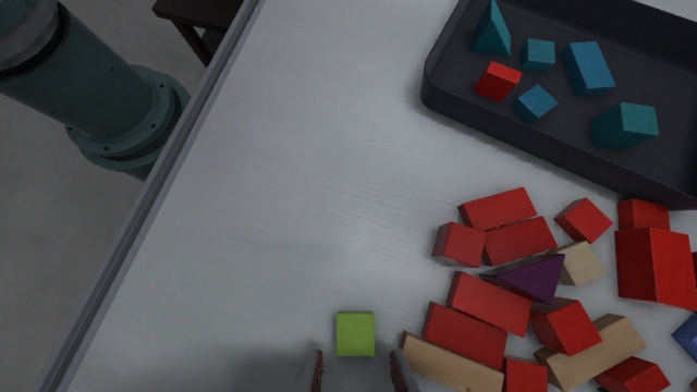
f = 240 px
Prompt: From this vantage point, how far off is the red square block near 575,218? Say it as you would aloud.
Response: two hundred eleven millimetres

Prompt: From the camera, how far is the lime green block near 349,323? Say it as you would aloud.
Response: one hundred ninety millimetres

Prompt: Which is the far one, the purple triangle block near 528,272 or the spot at pixel 12,144?
Response: the spot at pixel 12,144

Prompt: From the camera, how far is the red plank near 472,291? Say it as you would aloud.
Response: one hundred ninety-six millimetres

Prompt: please estimate depth for the red cube near 454,242
Say it as you would aloud.
Response: one hundred ninety-two millimetres

Prompt: The spot at pixel 475,321 and the spot at pixel 64,100: which is further from the camera?
Response: the spot at pixel 64,100

Prompt: Tell me how far into the scene the spot at pixel 132,14 sits, measured from the camera. Say it as you would aloud.
Response: one thousand two hundred seventy millimetres

